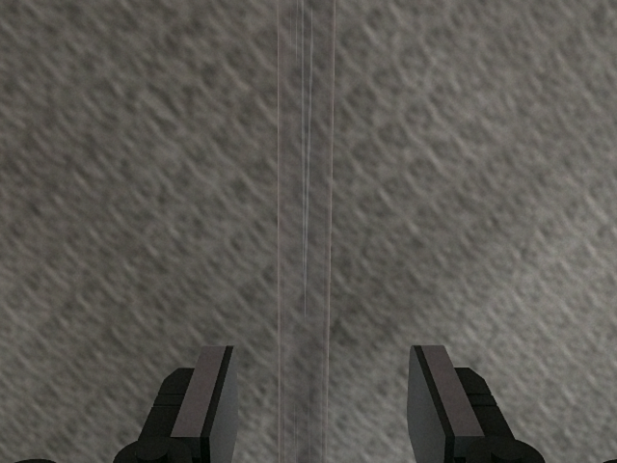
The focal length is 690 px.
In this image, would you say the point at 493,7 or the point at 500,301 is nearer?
the point at 493,7

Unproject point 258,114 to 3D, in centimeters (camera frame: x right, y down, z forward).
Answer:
(-1.2, -2.9, 17.2)

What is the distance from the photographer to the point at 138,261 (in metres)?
0.18

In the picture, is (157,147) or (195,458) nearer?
(195,458)

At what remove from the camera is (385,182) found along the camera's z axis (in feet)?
0.58

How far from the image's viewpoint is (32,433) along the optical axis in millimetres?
196

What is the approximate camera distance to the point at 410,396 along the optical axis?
153mm

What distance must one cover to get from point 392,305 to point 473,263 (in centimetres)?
2.4

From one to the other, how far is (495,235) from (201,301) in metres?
0.08

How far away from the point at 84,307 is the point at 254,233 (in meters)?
0.05

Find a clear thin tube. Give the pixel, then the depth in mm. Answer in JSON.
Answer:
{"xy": [296, 408], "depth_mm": 179}

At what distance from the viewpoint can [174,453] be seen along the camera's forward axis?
0.11 metres

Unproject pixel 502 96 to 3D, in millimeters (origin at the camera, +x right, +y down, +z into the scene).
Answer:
(48, -33, 171)

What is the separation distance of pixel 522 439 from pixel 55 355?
0.434ft

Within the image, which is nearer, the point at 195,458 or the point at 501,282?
the point at 195,458

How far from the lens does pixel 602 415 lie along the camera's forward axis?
0.641 feet

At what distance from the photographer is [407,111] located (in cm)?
17.2

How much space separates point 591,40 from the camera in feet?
0.55
